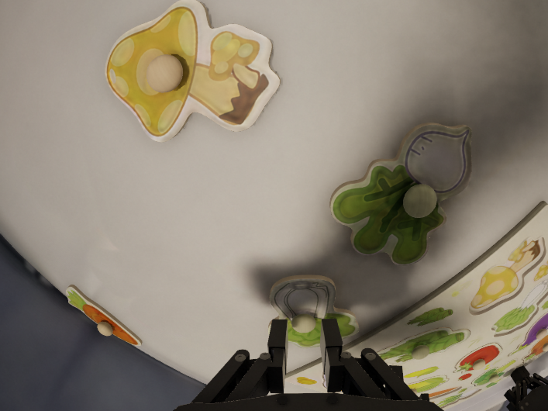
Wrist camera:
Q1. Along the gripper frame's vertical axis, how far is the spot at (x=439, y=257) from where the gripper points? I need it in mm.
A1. Move 36 millimetres up.

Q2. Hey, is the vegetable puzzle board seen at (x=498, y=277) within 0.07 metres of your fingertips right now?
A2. No.

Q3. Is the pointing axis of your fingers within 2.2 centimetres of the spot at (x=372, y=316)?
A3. No.

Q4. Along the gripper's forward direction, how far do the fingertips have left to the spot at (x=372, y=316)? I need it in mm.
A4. Approximately 24 millimetres.

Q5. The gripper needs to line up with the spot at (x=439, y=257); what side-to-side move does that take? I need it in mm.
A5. 70 millimetres to the right.

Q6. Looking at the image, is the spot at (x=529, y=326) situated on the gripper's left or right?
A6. Right.

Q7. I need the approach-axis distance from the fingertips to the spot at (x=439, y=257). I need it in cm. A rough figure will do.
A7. Approximately 1 centimetre.

